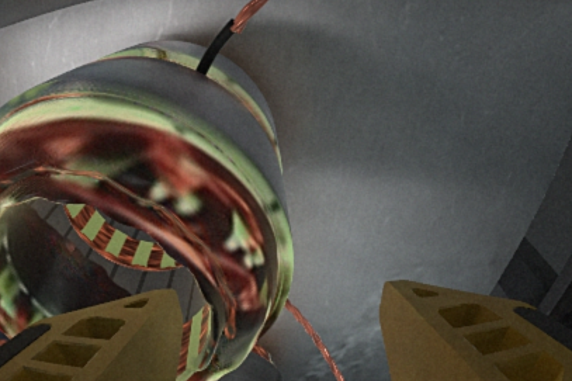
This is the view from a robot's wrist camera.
wrist-cam end effector alignment to point <399, 89>:
right by 2.6 inches / up by 1.3 inches
hand lateral shift for point <364, 234>:
right by 2.3 inches
sideways move to point <76, 243>:
left by 3.2 inches
gripper advance to level with point <76, 243>:
1.8 inches
point <399, 89> forward separation from the gripper tips along the gripper's pointing direction:
4.6 inches
point <364, 234> z-depth:
8.9 inches
